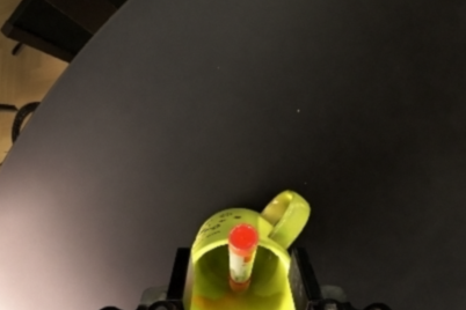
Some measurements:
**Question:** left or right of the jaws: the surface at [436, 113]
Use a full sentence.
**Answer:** To center on the surface at [436, 113], the arm must translate right.

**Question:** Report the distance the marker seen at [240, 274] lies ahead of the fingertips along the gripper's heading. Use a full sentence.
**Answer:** Depth-wise, along the approach, the marker seen at [240, 274] lies in front of the fingers by 3.3 cm.

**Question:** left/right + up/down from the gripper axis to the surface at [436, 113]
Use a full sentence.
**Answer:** To center the surface at [436, 113] on the tool axis, the gripper moves 22.2 cm to the right and 5.3 cm up.

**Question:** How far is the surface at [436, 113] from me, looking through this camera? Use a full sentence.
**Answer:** Judging by eye, the surface at [436, 113] is 26.7 cm from the camera.

